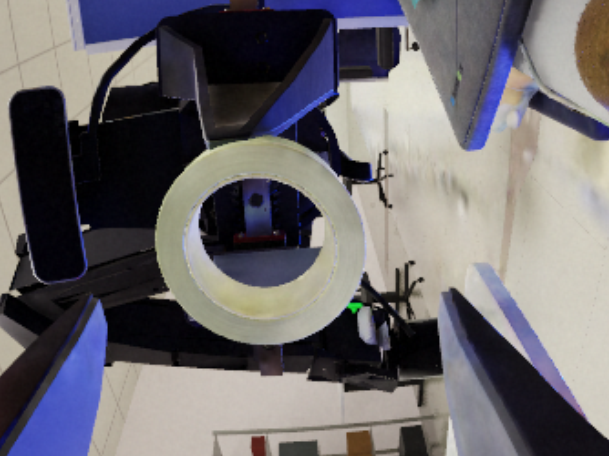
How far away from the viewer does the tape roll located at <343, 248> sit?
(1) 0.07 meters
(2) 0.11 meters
2
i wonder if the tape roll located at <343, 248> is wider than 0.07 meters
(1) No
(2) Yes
1
